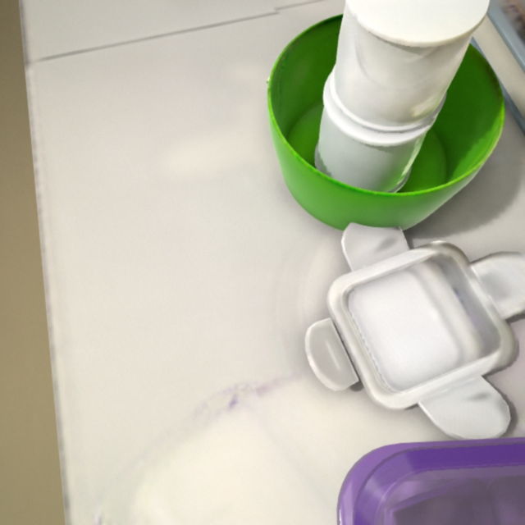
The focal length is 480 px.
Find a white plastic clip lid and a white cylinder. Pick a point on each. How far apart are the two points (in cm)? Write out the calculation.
White plastic clip lid: pixel (413, 303), depth ≈ 21.5 cm
White cylinder: pixel (360, 152), depth ≈ 20.3 cm
Gap in the image plane ≈ 7.0 cm
Depth gap = 21.5 − 20.3 = 1.2 cm
Total distance = √(gap in the image plane² + depth gap²) = √(7.0² + 1.2²) = 7.1 cm
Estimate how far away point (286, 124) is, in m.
0.246
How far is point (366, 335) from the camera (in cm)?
21.0
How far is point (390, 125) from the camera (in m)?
0.192
